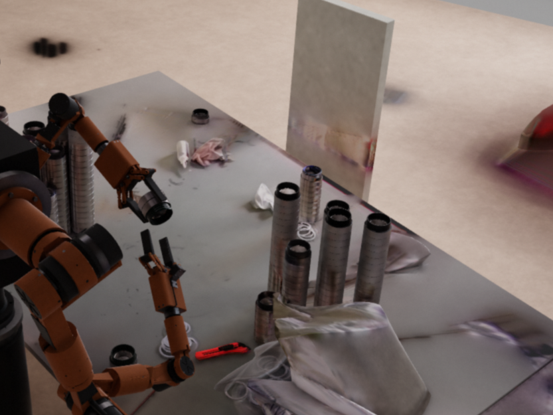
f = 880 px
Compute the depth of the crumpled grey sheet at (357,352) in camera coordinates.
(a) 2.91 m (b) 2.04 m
b
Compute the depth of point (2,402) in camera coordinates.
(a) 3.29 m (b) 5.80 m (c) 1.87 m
c
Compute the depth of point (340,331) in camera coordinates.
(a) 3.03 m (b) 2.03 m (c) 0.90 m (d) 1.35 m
b
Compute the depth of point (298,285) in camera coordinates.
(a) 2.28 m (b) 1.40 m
a
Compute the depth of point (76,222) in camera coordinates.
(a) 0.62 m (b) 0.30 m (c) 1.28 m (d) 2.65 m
d
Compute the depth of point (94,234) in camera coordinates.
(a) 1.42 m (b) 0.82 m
a
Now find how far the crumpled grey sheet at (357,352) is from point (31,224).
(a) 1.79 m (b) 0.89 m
b
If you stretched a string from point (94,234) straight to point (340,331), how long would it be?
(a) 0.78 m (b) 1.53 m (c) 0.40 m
a
